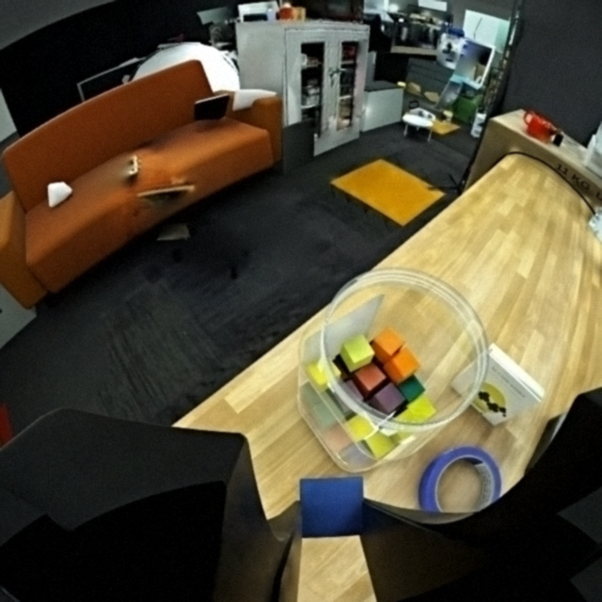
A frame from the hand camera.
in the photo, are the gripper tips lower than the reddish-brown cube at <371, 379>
Yes
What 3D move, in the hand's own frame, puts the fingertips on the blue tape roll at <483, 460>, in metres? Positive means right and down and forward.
[0.202, 0.128, 0.137]
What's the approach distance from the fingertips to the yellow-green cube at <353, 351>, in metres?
0.192
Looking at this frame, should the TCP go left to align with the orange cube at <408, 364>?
No
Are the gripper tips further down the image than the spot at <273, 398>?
Yes
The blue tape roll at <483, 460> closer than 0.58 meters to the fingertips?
Yes
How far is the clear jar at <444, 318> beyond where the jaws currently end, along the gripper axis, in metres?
0.139
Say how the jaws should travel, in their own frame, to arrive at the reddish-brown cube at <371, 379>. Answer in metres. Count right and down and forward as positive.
[0.064, 0.034, 0.193]
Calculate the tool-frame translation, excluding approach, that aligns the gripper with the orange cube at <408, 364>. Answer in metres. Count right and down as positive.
[0.099, 0.012]
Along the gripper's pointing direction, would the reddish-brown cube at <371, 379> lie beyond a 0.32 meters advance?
No
